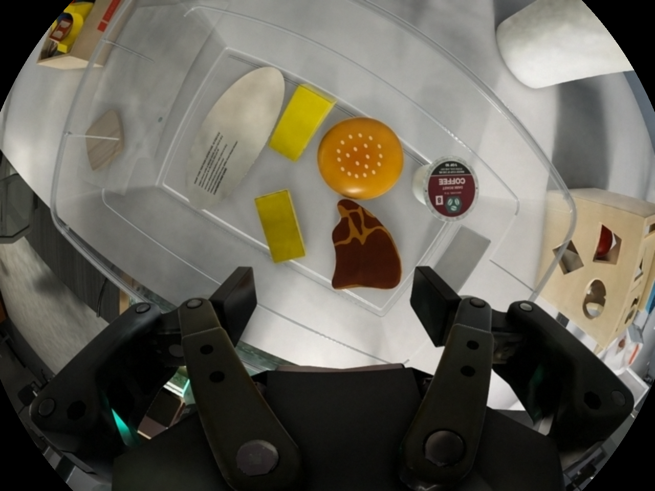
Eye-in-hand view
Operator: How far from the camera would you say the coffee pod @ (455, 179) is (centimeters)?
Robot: 15.8
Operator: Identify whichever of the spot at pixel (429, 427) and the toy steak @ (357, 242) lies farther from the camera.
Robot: toy steak @ (357, 242)
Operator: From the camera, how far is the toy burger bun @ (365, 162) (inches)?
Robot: 7.2
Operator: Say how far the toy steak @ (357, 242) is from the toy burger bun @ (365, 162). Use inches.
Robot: 2.7
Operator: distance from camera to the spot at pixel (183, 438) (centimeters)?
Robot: 2.7
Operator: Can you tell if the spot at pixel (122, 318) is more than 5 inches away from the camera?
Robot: nope
